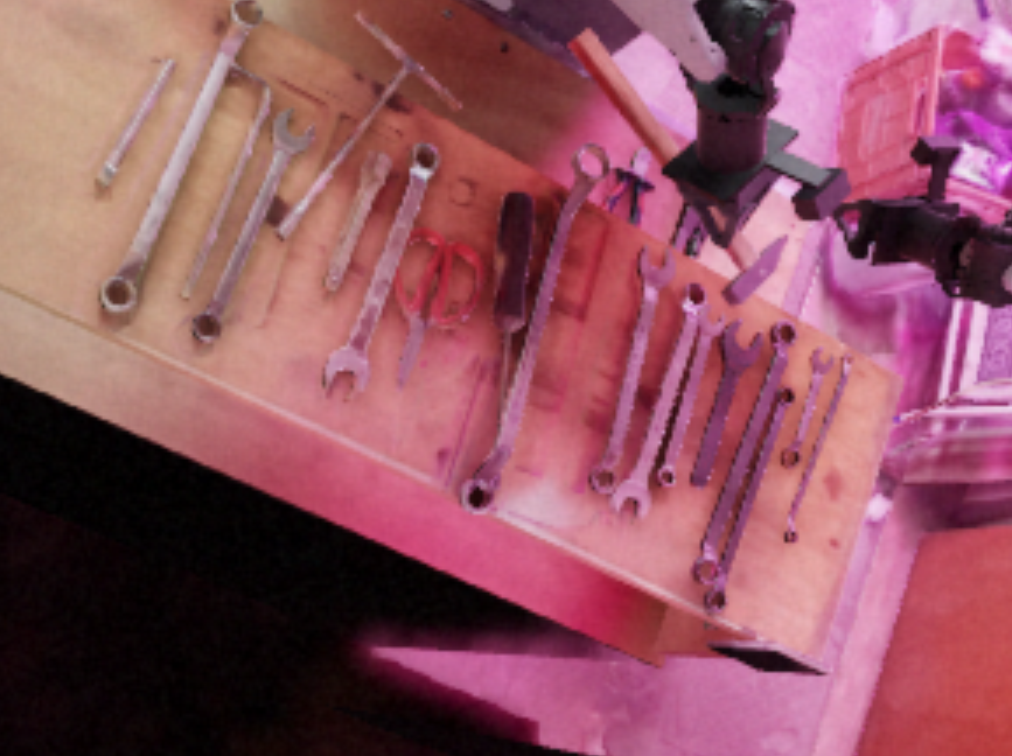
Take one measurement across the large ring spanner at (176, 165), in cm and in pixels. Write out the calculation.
True size ≈ 29.8 cm
Edge pixels: (108, 314), (253, 0)
Size in pixels = √((253 - 108)² + (314 - 0)²) = 346 px
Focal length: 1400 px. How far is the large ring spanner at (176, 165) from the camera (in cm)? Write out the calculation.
Distance from the camera = focal length · true size / size in pixels = 1400 · 29.8 / 346 = 120.6 cm
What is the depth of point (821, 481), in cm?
136.9
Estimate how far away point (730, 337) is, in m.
1.334
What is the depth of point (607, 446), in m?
1.266
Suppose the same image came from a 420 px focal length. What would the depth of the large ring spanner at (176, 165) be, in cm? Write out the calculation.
Distance from the camera = focal length · true size / size in pixels = 420 · 29.8 / 346 = 36.2 cm
